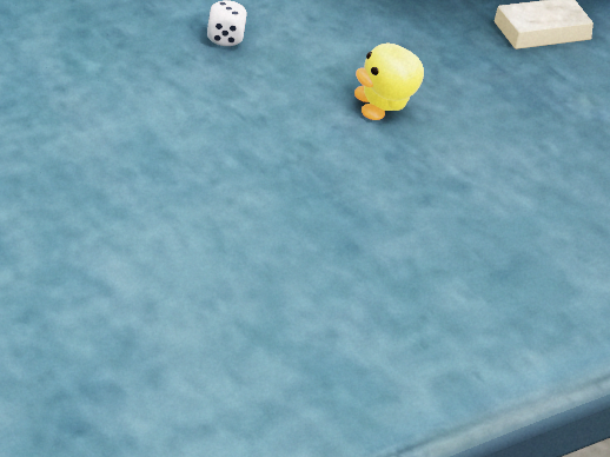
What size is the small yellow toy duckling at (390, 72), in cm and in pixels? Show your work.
Actual span ≈ 3.8 cm
Endpoints: (361, 112), (408, 50)
Span in pixels = sqrt((408 - 361)^2 + (112 - 50)^2) = 78 px
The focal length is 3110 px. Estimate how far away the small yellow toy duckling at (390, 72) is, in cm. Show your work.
Depth = focal length * actual span / span in pixels = 3110 * 3.8 / 78 = 151.5 cm
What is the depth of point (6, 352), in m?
1.353
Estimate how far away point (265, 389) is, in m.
1.345
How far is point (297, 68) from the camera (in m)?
1.549
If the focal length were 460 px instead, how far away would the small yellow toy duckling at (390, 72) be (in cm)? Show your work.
Depth = focal length * actual span / span in pixels = 460 * 3.8 / 78 = 22.4 cm
